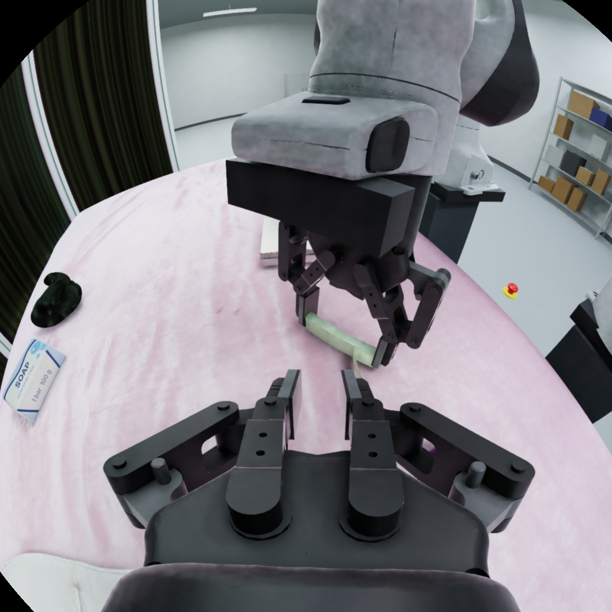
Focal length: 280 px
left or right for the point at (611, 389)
Confirmed: right.

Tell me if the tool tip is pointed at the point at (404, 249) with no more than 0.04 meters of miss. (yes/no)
No.

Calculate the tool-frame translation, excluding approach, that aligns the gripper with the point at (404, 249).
Shift 5.3 centimeters right and 7.7 centimeters up.

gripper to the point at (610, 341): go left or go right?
The answer is right.

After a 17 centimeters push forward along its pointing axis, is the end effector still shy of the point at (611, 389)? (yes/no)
No.

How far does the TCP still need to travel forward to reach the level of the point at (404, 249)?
Still 3.8 centimeters.

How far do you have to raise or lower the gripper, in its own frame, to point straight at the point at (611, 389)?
Move 6.9 centimeters down.

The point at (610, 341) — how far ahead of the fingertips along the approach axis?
The point at (610, 341): 8.8 centimeters.

